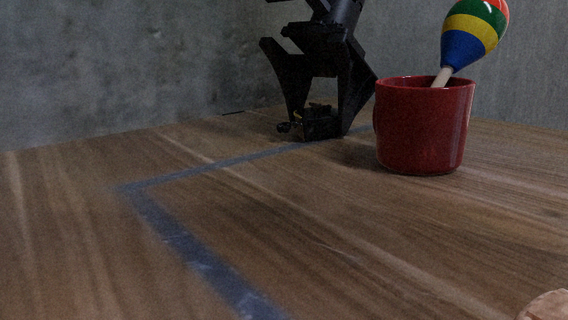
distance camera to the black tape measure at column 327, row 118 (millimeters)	469
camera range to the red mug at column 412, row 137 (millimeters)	345
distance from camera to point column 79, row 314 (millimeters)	196
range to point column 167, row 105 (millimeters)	606
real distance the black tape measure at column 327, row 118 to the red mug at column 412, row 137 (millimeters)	142
